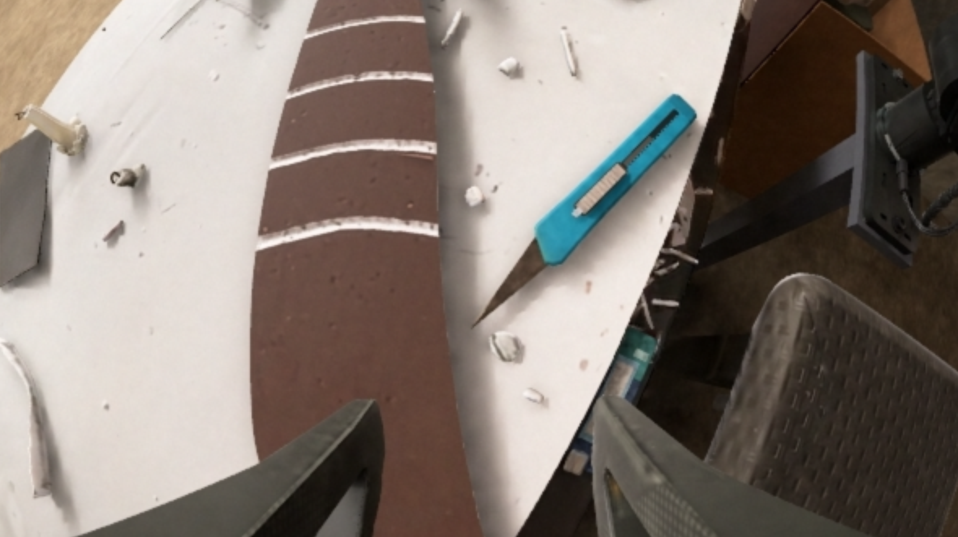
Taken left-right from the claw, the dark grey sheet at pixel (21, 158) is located 0.388 m to the left.
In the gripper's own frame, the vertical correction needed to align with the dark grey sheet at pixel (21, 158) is 0.040 m up.
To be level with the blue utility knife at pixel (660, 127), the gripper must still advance 0.207 m.
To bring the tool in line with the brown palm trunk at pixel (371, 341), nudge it left.
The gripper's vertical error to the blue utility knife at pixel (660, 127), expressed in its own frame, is 0.035 m up.
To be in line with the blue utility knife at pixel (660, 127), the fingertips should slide 0.106 m to the right.
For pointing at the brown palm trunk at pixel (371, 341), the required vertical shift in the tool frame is down.
